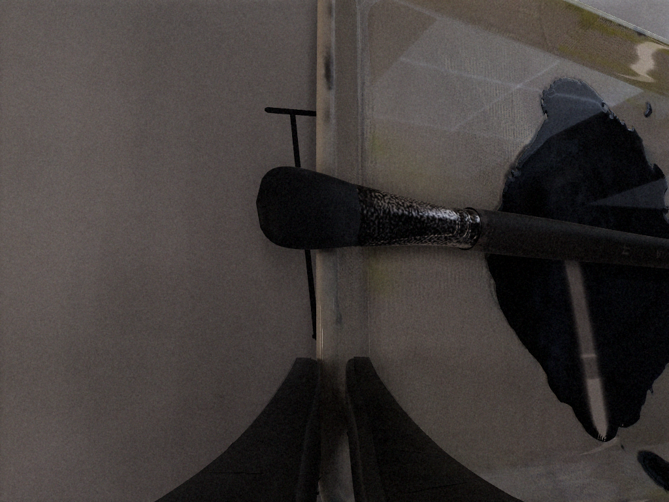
The scene depth at the dark paint brush at (x=306, y=216) is 11.7 cm.
Of pixel (x=263, y=53) and pixel (x=79, y=61), the one nearer the lens is pixel (x=79, y=61).
distance from pixel (x=263, y=53) to the dark paint brush at (x=306, y=216) is roughly 8.4 cm
Along the camera's viewing axis, pixel (x=212, y=85) is 16.0 cm out.
Pixel (x=540, y=319) has a depth from the camera of 16.9 cm.
The scene depth at pixel (x=559, y=282) is 17.6 cm.
Pixel (x=212, y=85) and pixel (x=79, y=61) sit about 3.9 cm from each other.
The range from the camera to pixel (x=6, y=258) is 12.6 cm.
